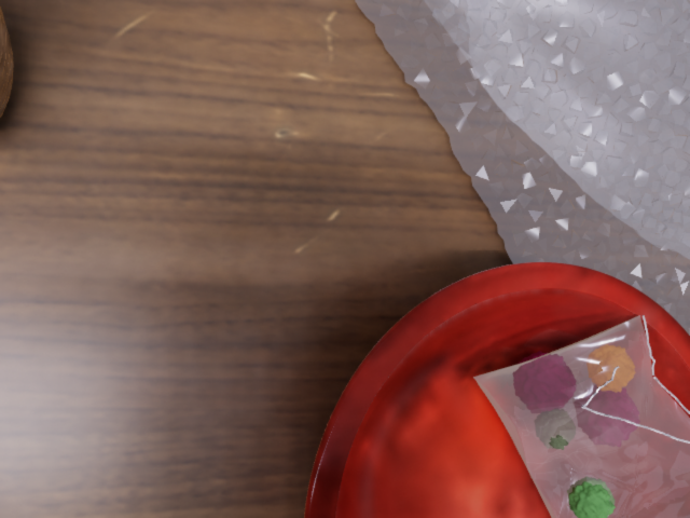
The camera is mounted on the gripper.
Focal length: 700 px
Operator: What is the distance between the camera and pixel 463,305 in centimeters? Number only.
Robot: 21.6
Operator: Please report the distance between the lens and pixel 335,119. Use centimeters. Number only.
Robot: 26.5
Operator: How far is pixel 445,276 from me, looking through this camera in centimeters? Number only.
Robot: 27.6
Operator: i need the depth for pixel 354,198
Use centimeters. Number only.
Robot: 26.5
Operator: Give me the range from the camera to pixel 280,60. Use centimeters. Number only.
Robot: 25.9
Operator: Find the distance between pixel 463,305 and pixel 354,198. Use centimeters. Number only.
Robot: 7.0
